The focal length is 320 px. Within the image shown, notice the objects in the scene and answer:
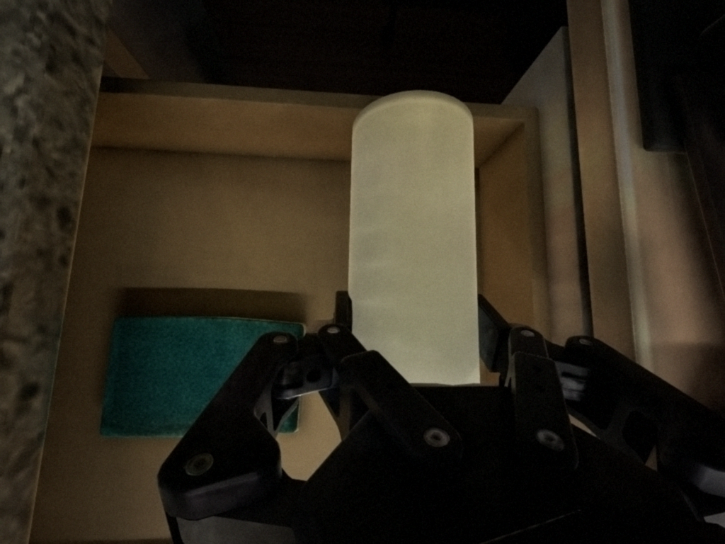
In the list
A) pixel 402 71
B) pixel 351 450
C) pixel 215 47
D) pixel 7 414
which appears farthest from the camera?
pixel 402 71

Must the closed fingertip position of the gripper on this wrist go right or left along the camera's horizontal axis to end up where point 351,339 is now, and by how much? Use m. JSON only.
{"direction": "left", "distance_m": 0.027}

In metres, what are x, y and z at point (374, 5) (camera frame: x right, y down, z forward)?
(0.040, -0.916, 1.105)

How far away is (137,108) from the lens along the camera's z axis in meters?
0.19

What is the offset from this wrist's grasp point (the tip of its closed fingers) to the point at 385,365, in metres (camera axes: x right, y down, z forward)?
(-0.017, 0.009, -0.078)

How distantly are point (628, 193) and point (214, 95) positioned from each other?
0.692 ft

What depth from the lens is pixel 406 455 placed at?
2.74 inches

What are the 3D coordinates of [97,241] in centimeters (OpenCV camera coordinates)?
(-18.8, -2.2, 22.8)

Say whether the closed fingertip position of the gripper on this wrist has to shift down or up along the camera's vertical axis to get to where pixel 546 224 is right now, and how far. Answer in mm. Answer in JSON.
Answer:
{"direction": "up", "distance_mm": 45}

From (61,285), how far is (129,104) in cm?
12.2

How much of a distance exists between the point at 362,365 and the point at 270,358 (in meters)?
0.03

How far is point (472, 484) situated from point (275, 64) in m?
1.25

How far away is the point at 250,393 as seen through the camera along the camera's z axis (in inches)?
3.37

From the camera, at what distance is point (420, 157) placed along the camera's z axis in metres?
0.14

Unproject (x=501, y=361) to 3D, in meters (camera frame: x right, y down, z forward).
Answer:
(0.056, 0.036, 0.130)

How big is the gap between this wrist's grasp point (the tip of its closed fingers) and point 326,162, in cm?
13.8

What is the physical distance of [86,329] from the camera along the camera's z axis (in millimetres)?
220

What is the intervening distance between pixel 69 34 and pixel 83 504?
10.33 inches

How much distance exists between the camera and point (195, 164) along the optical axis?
241mm

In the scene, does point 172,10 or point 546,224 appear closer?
point 546,224

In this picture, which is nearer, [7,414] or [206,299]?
[7,414]

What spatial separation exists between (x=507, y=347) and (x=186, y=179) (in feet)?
0.79

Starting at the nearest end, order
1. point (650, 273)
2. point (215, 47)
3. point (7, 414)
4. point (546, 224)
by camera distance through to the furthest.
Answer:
1. point (7, 414)
2. point (650, 273)
3. point (546, 224)
4. point (215, 47)

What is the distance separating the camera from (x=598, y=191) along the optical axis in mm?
144

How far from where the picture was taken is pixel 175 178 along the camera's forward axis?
238 mm

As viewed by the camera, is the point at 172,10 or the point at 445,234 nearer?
the point at 445,234

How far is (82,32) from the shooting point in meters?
0.13
